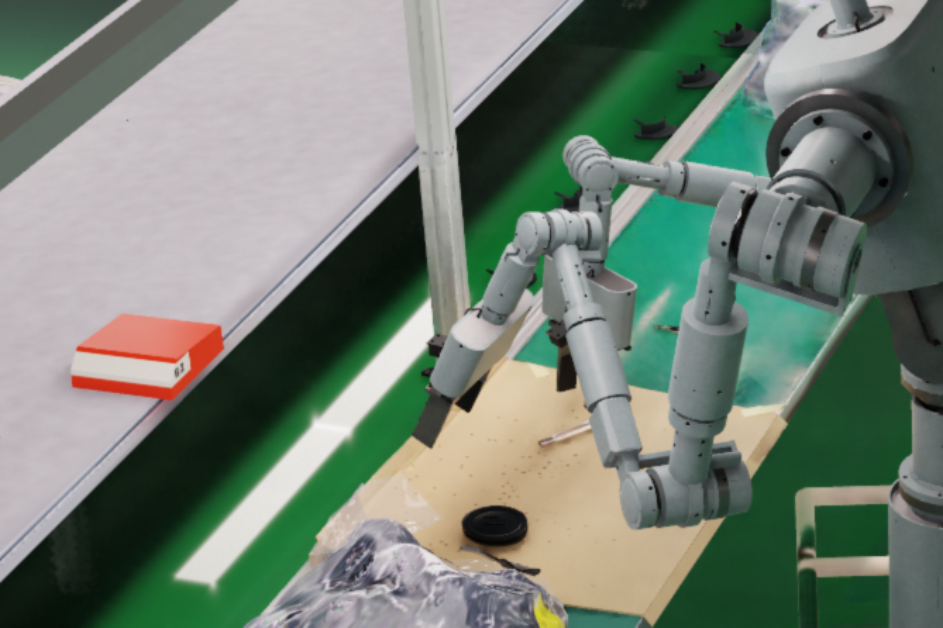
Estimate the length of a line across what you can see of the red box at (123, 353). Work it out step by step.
Actual size ≈ 15.3 cm
Edges: (76, 348), (208, 364)
Size in the image = √((208 - 76)² + (364 - 348)²) = 133 px
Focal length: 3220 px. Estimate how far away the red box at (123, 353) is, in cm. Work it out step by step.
Depth = focal length · actual size / size in the image = 3220 · 15.3 / 133 = 370.4 cm
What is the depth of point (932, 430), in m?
3.849
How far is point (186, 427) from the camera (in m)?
4.449
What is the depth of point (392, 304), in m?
4.743
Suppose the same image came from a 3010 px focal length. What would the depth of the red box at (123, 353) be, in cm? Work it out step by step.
Depth = focal length · actual size / size in the image = 3010 · 15.3 / 133 = 346.3 cm
